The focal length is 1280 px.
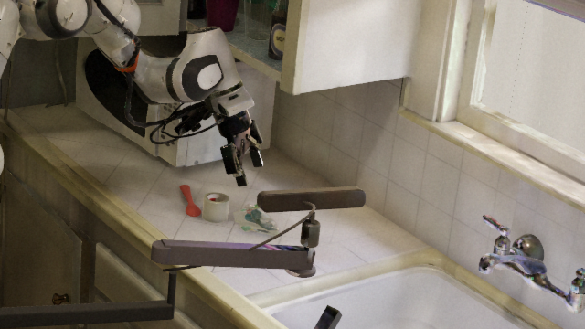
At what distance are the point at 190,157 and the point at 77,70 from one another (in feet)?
1.482

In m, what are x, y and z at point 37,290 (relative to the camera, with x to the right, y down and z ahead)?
(-0.627, 0.310, 3.154)

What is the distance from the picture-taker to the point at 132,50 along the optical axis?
8.533 feet

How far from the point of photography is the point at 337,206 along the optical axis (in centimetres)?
204.9

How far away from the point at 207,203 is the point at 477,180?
1.921 feet

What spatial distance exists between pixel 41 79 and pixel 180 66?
2.743 feet

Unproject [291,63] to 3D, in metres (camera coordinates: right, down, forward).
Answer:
(-0.003, -0.203, 2.579)

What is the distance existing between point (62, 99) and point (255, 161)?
0.778m

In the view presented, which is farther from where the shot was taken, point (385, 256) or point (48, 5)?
point (385, 256)

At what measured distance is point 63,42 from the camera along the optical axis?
10.828 ft

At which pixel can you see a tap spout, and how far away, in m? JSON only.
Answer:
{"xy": [529, 263], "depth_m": 2.377}

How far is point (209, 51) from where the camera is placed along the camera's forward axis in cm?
262.1

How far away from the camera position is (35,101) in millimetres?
3316

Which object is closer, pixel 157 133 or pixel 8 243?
pixel 157 133

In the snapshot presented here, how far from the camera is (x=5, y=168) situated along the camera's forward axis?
3.188 metres

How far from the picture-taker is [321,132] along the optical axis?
306.3 centimetres

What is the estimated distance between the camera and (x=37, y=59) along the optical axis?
3.273 m

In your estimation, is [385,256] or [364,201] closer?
[364,201]

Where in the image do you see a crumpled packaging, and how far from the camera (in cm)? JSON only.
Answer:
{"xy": [253, 218], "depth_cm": 278.6}
